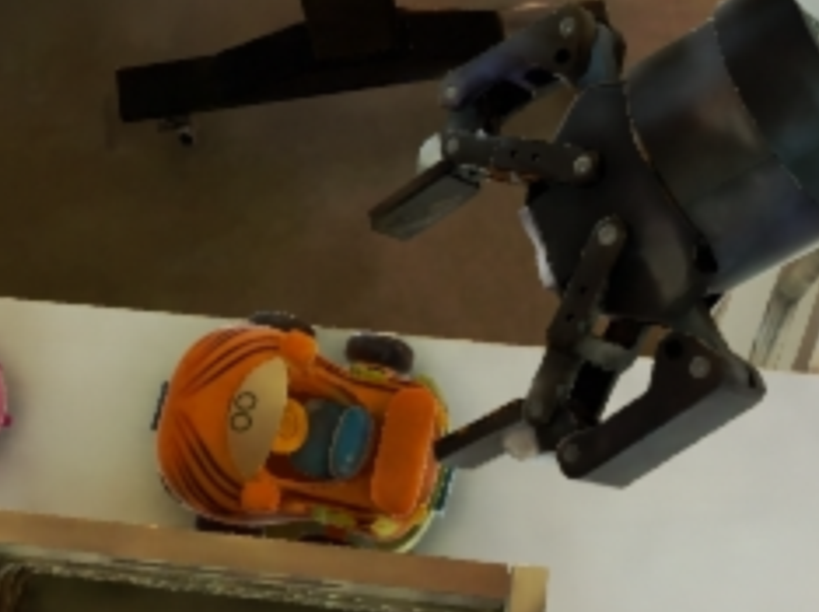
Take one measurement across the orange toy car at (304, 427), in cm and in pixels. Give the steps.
True size ≈ 7.2 cm
Endpoints: (295, 521), (314, 337)
Size in pixels = √((314 - 295)² + (521 - 337)²) = 185 px
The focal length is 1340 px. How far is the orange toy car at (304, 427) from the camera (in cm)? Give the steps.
Distance = focal length × true size / size in pixels = 1340 × 7.2 / 185 = 52.2 cm
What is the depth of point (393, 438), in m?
0.507
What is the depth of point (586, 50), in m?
0.431
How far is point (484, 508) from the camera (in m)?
0.556
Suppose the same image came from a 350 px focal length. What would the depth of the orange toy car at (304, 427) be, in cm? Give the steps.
Distance = focal length × true size / size in pixels = 350 × 7.2 / 185 = 13.6 cm
